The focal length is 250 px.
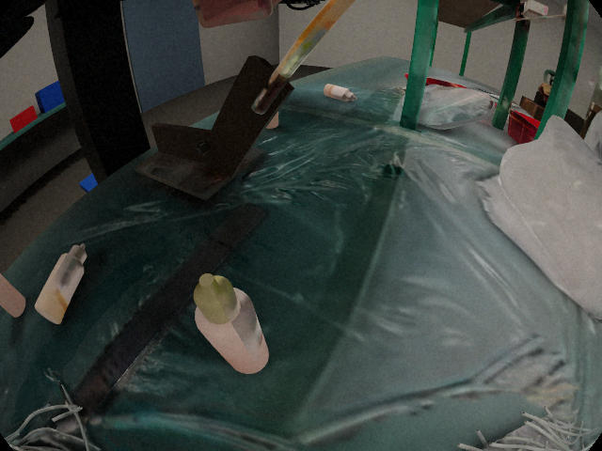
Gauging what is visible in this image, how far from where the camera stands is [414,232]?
0.933 ft

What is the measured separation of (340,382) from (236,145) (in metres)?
0.29

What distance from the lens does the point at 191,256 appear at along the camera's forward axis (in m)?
0.25

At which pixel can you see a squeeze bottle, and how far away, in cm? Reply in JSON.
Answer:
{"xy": [214, 301], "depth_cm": 10.4}

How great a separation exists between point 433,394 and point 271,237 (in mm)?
225

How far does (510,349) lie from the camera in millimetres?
168

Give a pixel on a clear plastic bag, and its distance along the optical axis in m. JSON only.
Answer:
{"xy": [450, 108], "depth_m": 0.467}

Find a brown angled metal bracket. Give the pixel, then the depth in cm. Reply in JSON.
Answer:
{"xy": [222, 147], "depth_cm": 31.7}

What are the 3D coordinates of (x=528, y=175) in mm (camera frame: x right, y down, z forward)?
(417, -92, 323)

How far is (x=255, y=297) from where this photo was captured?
22.3cm

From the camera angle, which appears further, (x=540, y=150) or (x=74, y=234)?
(x=540, y=150)

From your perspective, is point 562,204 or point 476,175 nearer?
point 562,204

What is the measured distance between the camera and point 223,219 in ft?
0.97

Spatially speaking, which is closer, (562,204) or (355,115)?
(562,204)

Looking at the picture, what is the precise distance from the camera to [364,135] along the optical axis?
0.48 meters

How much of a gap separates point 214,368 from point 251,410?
0.148ft

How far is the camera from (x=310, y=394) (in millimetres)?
161

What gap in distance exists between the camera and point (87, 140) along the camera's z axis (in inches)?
17.36

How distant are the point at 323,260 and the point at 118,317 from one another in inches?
8.69

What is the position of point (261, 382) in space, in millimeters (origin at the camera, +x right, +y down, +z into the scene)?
(-31, 122, 167)
